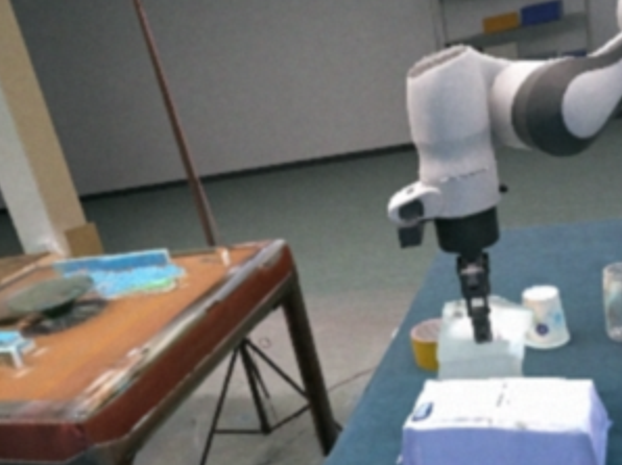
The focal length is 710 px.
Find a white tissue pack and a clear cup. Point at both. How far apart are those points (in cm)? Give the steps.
White tissue pack: pixel (508, 430), depth ≈ 78.3 cm
Clear cup: pixel (616, 292), depth ≈ 106.5 cm
Offset in the image plane ≈ 28.7 cm
Depth offset = 106.5 - 78.3 = 28.2 cm
Total distance = √(offset in the image plane² + depth offset²) = √(28.7² + 28.2²) = 40.2 cm
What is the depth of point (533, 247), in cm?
157.5
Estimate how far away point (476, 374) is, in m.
0.93
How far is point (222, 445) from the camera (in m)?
2.54
